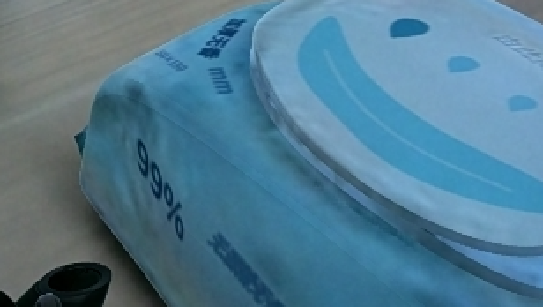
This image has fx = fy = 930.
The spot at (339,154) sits 18 cm from the camera.
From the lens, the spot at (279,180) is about 18 cm away.
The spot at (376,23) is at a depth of 22 cm.
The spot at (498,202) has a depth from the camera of 17 cm.
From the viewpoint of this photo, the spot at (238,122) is 20 cm away.
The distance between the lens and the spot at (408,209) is 17 cm.
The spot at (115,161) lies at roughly 23 cm from the camera.
